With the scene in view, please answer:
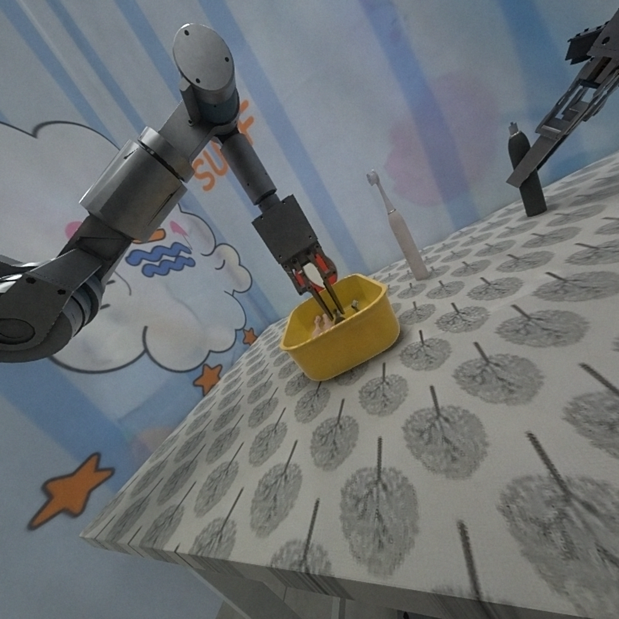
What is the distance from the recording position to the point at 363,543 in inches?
4.51

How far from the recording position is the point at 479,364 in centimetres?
17.1

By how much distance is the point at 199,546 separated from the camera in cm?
16.6

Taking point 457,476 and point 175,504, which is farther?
point 175,504

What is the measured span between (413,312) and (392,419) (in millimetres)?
176

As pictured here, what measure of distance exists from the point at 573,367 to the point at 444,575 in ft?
0.467

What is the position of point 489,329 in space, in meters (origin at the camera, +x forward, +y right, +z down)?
(0.197, 0.172, 0.019)

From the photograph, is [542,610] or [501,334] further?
[501,334]

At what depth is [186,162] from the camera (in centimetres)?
26.1

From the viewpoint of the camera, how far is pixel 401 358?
0.750ft

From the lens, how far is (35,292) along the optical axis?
0.166m

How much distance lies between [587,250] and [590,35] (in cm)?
24.6

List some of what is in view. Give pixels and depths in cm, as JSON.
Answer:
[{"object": "black toothbrush", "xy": [534, 194], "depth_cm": 34.3}, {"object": "pale toothbrush", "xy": [420, 275], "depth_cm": 37.9}]

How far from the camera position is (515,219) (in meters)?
0.390

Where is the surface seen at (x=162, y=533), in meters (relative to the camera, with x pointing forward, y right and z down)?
(0.198, -0.142, 0.216)

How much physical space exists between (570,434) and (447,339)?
113mm

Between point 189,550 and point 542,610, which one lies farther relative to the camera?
point 189,550

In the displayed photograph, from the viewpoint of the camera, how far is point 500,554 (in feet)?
0.289
